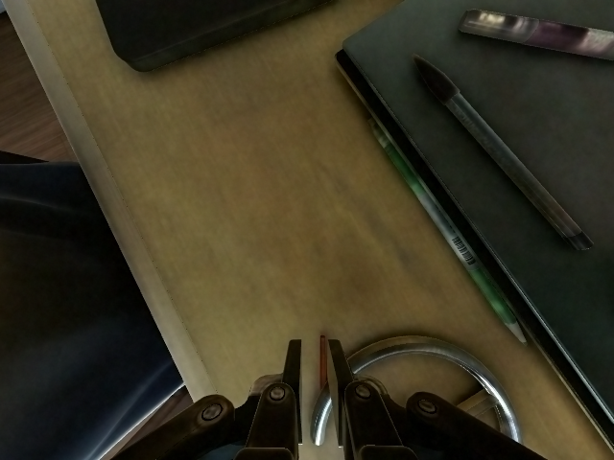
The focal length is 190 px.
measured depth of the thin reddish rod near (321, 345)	5.0 in.
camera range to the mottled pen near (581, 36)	4.3 in.
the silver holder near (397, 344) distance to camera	4.8 in.
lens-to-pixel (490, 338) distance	5.2 in.
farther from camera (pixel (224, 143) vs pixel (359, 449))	Pixel (224, 143).
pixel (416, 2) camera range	4.7 in.
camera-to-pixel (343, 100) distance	5.5 in.
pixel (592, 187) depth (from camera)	4.5 in.
